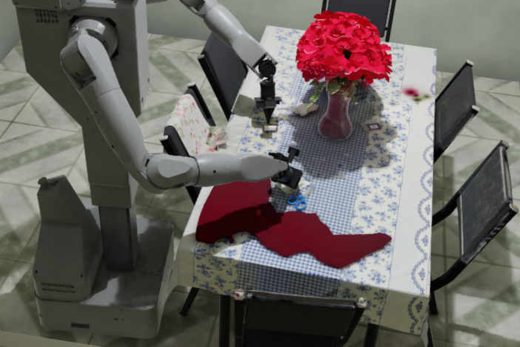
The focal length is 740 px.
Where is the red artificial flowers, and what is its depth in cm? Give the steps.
Pixel: (330, 42)
Edge pixels: (298, 62), (386, 53)
Span in the image = √((386 − 298)² + (62 − 53)²) = 88 px
Real span ≈ 32.6 cm
Distance from the camera = focal length × real span ÷ span in the image = 740 × 32.6 ÷ 88 = 274.1 cm
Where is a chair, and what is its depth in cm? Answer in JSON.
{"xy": [475, 221], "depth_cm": 260.3}
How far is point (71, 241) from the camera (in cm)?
295.7
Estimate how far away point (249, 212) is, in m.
2.544
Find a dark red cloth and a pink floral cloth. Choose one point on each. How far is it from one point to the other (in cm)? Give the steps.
Dark red cloth: at (221, 207), depth ≈ 255.4 cm
Pink floral cloth: at (192, 134), depth ≈ 281.1 cm
Difference across the image ≈ 26.7 cm
Depth difference = 281.1 − 255.4 = 25.7 cm
Total distance = √(difference across the image² + depth difference²) = √(26.7² + 25.7²) = 37.1 cm
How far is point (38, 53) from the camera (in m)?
2.444
